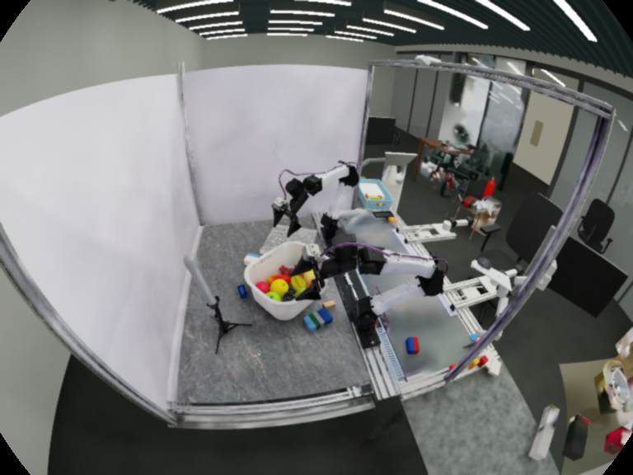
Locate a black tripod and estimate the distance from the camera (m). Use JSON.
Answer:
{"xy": [225, 326], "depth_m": 0.880}

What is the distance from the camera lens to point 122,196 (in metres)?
0.614

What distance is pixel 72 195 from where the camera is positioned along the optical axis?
377 mm

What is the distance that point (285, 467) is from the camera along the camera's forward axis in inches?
39.94

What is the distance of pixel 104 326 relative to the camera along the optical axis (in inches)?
18.00

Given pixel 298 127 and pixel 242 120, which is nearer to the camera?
pixel 242 120

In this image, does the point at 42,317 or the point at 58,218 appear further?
the point at 58,218

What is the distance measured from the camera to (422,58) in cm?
65.9

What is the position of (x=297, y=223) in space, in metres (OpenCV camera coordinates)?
(-0.084, -0.063, 1.115)

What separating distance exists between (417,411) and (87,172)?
1248mm

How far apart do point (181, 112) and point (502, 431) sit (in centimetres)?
208.0

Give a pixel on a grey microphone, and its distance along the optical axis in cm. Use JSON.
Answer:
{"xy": [192, 262], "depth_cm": 73.1}

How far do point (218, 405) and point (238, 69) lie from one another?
1.510 m

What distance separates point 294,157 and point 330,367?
1136mm

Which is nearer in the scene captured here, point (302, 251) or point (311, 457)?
point (302, 251)

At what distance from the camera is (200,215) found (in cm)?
152.4

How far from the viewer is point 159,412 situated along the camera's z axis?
554 mm

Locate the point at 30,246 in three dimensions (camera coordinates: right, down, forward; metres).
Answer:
(-0.506, 0.017, 0.248)

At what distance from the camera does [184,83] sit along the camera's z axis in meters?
1.037
